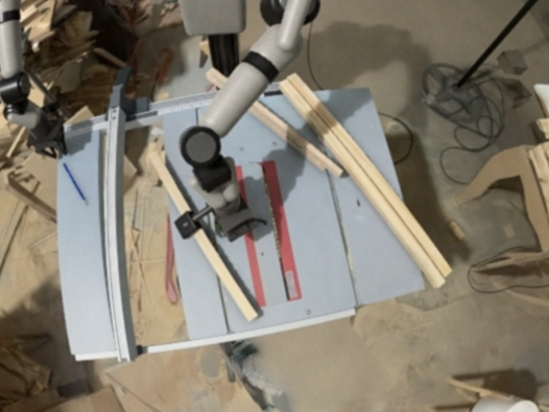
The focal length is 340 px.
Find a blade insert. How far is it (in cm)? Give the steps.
Pixel: (249, 174)
Opposite edges: (251, 162), (280, 303)
Size in the image = sqrt((280 - 251)^2 + (303 - 162)^2) = 144 px
Real size ≈ 33.5 cm
Depth = focal length * real size / size in the image = 340 * 33.5 / 144 = 79.1 cm
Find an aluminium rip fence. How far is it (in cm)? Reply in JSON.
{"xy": [115, 193], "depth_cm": 68.8}
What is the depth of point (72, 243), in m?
0.70
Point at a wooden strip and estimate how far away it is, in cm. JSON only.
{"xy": [323, 112], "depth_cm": 83.6}
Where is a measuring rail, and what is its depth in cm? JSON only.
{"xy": [152, 112], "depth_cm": 80.4}
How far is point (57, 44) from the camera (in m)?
0.97
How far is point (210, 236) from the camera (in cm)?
75.3
